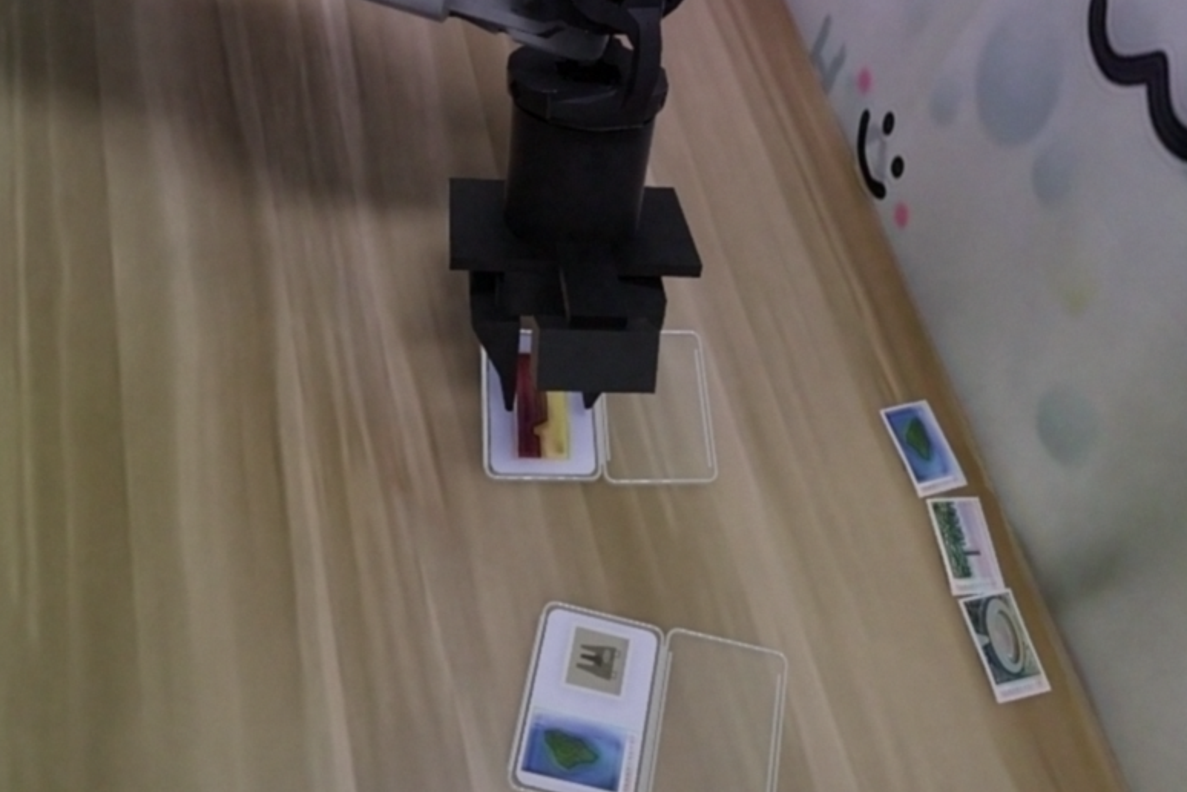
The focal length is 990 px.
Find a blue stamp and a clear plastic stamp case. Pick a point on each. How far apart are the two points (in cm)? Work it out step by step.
Blue stamp: at (605, 762), depth ≈ 42.4 cm
Clear plastic stamp case: at (724, 775), depth ≈ 43.3 cm
Difference in the image plane ≈ 5.4 cm
Depth difference = 43.3 - 42.4 = 0.9 cm
Total distance = √(difference in the image plane² + depth difference²) = √(5.4² + 0.9²) = 5.5 cm
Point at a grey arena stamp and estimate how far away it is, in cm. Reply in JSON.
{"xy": [1014, 645], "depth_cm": 48.6}
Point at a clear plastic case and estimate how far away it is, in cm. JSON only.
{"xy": [654, 427], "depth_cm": 50.2}
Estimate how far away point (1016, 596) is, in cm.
49.9
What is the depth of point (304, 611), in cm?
43.7
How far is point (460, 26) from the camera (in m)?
0.60
